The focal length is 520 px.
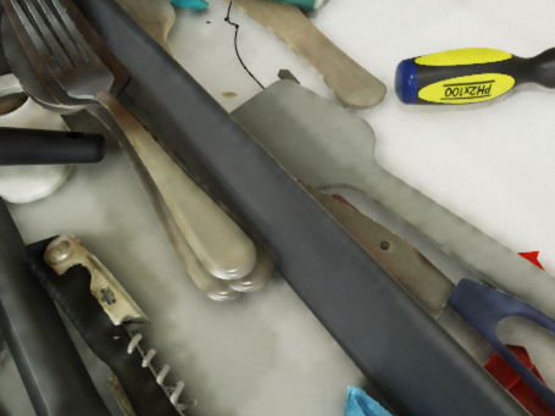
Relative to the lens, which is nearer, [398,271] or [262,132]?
[398,271]

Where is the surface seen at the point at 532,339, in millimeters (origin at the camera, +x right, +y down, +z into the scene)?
(103, 53, 208)

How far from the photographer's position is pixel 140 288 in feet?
0.756

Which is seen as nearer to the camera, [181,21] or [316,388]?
[316,388]

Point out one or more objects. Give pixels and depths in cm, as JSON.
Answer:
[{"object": "wooden spatula", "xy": [331, 67], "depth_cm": 30.7}, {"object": "fork", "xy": [203, 225], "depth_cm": 22.8}, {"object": "corkscrew knife", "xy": [76, 271], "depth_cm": 22.7}]

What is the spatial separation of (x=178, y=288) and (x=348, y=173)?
99mm

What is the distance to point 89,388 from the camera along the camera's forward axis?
0.204 m

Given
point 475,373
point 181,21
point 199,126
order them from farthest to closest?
point 181,21 → point 199,126 → point 475,373

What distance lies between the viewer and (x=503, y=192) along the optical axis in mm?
252

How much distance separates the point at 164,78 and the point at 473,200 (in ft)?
0.540

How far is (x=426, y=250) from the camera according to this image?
0.237 metres

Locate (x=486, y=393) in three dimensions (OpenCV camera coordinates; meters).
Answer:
(0.061, 0.054, 0.152)

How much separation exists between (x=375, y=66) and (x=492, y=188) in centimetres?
10.7

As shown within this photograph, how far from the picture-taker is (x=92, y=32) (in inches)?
12.10

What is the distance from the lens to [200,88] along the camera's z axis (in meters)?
0.243

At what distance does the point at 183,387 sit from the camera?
20.3 cm

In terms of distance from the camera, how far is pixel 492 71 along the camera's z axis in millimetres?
265

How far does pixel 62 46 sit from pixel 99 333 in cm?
18.4
